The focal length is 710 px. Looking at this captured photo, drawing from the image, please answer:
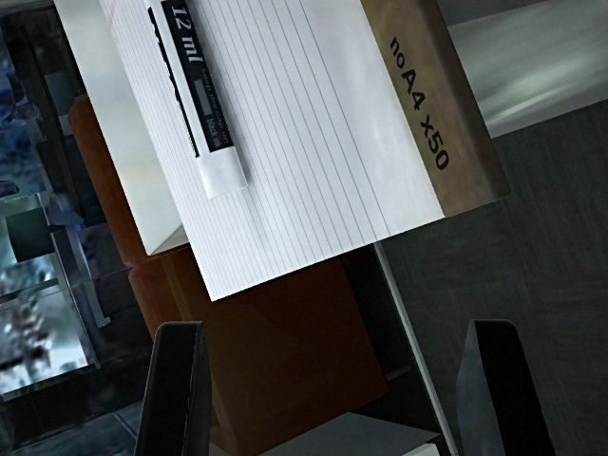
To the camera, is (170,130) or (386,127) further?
(170,130)

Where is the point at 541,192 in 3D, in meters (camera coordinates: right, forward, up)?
(0.569, 1.711, 0.086)

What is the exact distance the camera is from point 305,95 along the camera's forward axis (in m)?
0.23

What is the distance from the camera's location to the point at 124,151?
0.56 meters

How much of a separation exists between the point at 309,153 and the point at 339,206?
0.02 metres

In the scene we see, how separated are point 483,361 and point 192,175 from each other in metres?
0.29

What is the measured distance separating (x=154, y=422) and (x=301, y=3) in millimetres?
145

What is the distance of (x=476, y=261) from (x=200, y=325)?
2.00m

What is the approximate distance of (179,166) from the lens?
399mm

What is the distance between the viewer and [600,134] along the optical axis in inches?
58.74

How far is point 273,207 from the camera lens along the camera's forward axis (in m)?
0.28

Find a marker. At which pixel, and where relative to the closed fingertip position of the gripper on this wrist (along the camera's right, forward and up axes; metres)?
(189, 56), offset (-0.052, 0.168, 0.090)

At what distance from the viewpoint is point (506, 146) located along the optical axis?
1.77 meters

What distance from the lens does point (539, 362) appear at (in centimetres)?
193.1

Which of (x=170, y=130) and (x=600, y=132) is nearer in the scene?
(x=170, y=130)

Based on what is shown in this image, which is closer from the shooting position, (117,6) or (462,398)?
(462,398)

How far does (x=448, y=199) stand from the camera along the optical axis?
0.17 metres

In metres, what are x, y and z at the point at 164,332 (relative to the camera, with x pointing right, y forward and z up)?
(-0.021, 0.110, -0.016)
